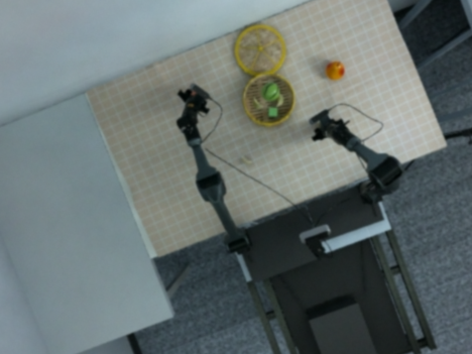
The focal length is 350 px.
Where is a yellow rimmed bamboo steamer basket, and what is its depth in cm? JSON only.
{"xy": [291, 95], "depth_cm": 151.6}
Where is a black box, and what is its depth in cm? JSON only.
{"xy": [336, 336], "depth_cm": 154.1}
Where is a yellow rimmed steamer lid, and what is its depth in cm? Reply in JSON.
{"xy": [256, 60], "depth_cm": 151.2}
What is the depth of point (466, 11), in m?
1.56
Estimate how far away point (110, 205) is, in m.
1.58
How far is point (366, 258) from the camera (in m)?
1.60
